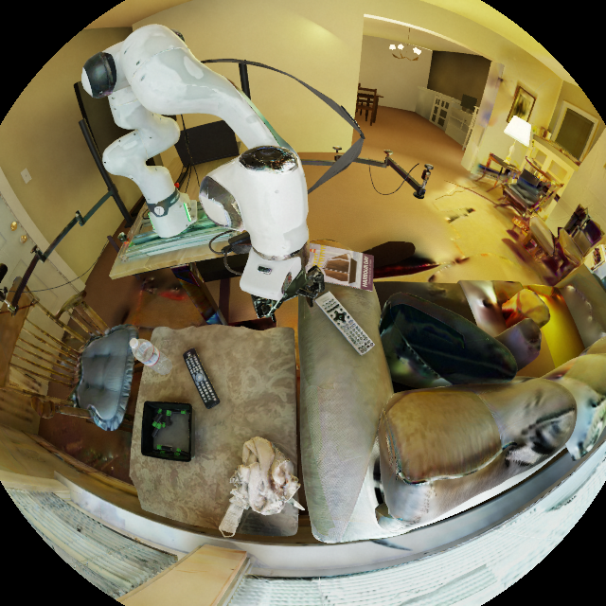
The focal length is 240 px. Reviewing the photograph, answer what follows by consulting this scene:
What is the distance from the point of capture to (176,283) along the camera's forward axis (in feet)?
5.357

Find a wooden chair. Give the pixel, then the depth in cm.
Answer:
(33, 300), 61.1 cm

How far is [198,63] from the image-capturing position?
20.7 centimetres

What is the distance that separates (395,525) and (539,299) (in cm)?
101.9

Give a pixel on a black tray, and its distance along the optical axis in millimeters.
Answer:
[169, 436], 565 millimeters

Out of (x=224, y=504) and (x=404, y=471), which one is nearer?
(x=404, y=471)

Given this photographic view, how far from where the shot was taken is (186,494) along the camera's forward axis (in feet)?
1.563

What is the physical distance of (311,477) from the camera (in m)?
0.445

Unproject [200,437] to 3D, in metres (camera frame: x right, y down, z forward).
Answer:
(-0.295, 0.388, 0.578)

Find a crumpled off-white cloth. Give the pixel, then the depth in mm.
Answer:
[260,479], 466 mm

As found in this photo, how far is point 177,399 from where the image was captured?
640 mm

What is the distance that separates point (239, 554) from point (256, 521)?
0.138 metres

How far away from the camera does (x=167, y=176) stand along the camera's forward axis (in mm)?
602

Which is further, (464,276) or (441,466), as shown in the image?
(464,276)

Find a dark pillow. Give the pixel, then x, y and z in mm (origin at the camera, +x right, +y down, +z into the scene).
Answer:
[417,356], at (321, 151, 619)

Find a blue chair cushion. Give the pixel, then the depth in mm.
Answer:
(109, 371), 776 mm

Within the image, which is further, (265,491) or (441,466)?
(265,491)

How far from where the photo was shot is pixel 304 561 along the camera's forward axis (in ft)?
1.321

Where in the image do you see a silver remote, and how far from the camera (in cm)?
(356, 341), 57.6 cm

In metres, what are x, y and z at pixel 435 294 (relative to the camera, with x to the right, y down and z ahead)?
(0.601, -0.037, 0.991)

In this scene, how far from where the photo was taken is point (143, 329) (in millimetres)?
1420

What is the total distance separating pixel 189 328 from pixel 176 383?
0.203 m

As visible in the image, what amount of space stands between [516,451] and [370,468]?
32.7 centimetres
